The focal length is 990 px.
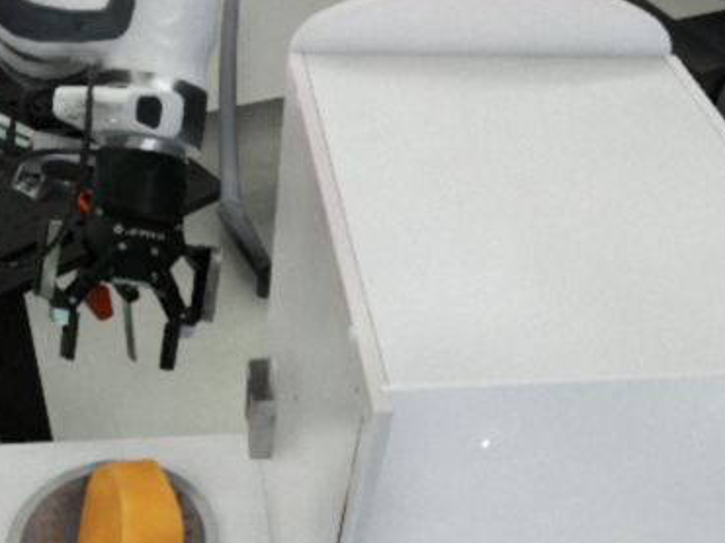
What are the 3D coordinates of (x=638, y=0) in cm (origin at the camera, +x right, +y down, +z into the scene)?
(63.8, -62.2, 239.7)

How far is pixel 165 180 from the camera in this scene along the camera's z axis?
2.492 ft

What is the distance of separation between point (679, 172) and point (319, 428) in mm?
247

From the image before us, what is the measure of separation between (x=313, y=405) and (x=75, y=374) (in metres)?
1.589

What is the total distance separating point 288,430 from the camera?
0.671m

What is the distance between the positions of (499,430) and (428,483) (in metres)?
0.046

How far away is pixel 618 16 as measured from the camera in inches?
25.47

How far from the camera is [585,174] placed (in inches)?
21.95

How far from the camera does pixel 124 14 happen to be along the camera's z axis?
741 mm

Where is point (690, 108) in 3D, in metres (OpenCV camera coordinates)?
(0.200, -0.098, 0.626)

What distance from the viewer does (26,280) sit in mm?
1169

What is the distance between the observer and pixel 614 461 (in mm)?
480

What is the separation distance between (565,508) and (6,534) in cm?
47.5

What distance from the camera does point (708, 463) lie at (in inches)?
19.50

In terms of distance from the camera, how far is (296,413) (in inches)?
24.88

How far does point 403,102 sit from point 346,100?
0.033m

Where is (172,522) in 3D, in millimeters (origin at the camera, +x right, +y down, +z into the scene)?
(-142, 188, 722)
